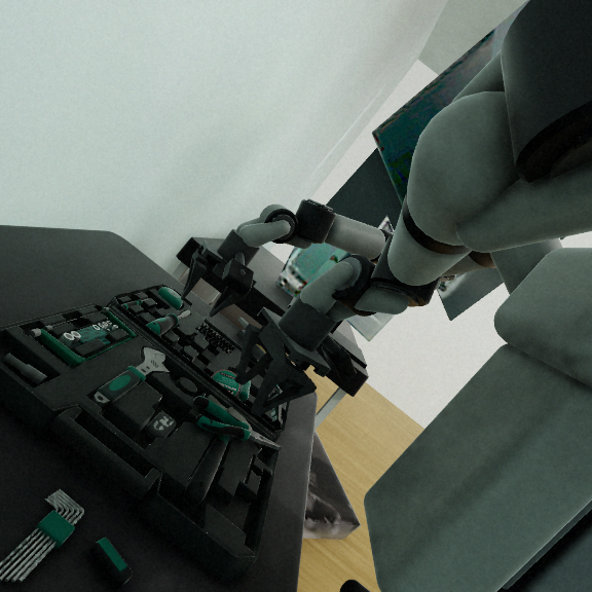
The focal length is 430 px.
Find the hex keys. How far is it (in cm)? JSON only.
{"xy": [57, 527], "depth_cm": 34.3}
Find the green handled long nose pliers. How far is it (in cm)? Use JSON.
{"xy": [242, 433], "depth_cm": 59.6}
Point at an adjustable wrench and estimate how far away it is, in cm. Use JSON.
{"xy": [153, 358], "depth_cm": 63.5}
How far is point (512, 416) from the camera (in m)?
0.418
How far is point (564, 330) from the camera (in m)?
0.386
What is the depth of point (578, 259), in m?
0.447
